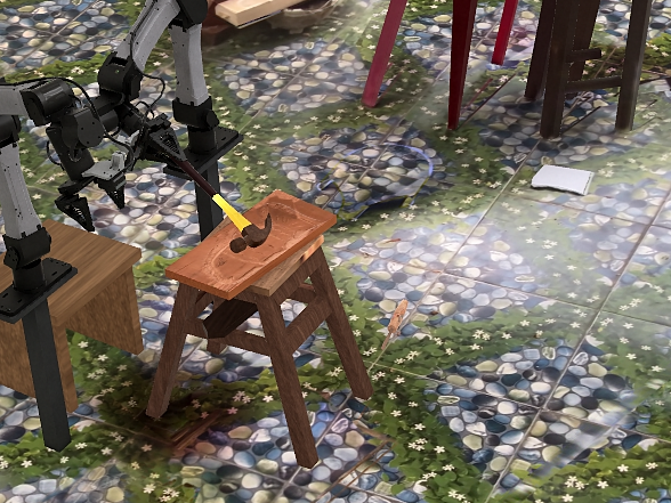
Judging by eye, the spot at (81,132) is 11.7 feet from the camera.
The small wooden stool near (302,260) lies at roughly 13.4 feet from the camera.
In this image, the depth of the red chair near (459,59) is roughly 17.1 feet.
